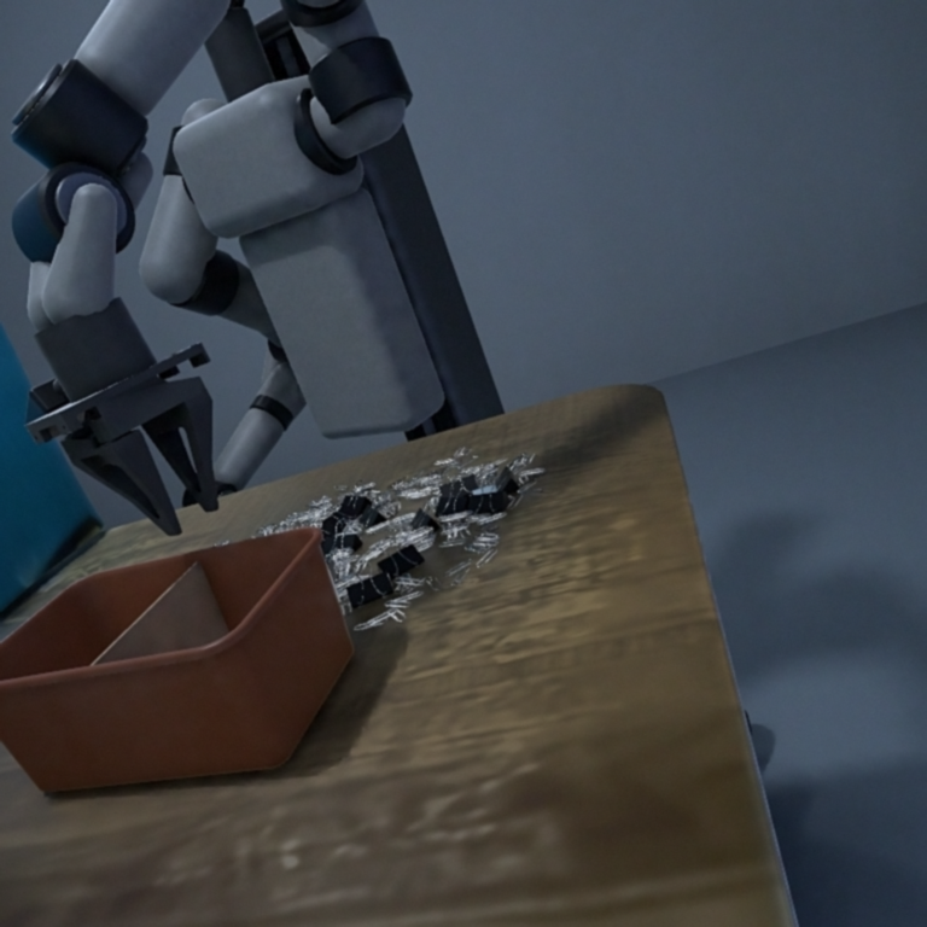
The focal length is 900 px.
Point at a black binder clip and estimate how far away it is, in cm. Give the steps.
Location: (385, 588)
Edge pixels: (346, 590), (387, 573)
Size in pixels = sqrt((387 - 346)^2 + (590 - 573)^2) = 44 px
True size: about 3.2 cm
Depth = focal length * true size / size in pixels = 900 * 3.2 / 44 = 65.5 cm
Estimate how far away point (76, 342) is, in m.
0.527
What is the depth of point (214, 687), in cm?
47.4
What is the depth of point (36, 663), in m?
0.589
